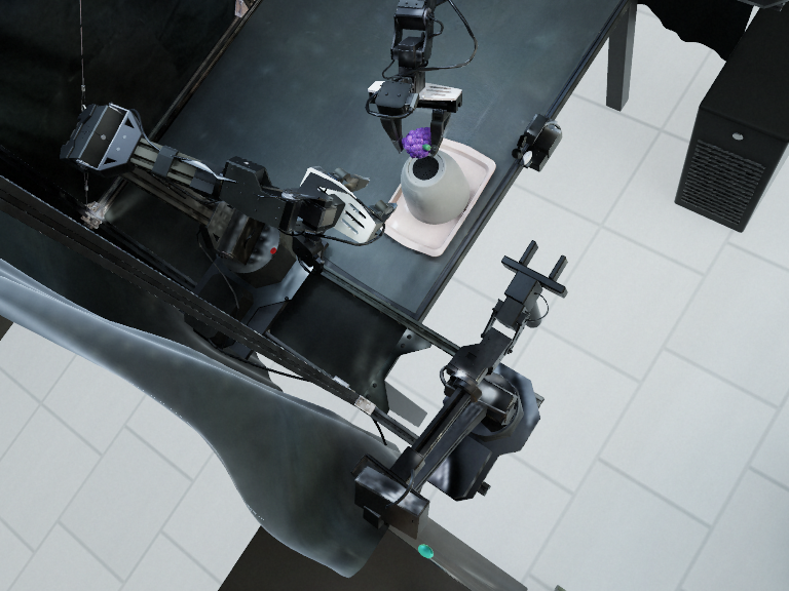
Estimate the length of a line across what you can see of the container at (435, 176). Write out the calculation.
Physical span: about 12.2 cm
Opposite edges: (403, 195), (467, 180)
Apparent span = sqrt((467 - 403)^2 + (195 - 180)^2) = 66 px
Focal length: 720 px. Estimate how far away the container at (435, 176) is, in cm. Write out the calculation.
Depth = focal length * physical span / apparent span = 720 * 12.2 / 66 = 133.1 cm
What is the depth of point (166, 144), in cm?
157.5
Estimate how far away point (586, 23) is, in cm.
140.8
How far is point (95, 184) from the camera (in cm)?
153.4
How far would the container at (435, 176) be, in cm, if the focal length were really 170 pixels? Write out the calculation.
Depth = focal length * physical span / apparent span = 170 * 12.2 / 66 = 31.4 cm
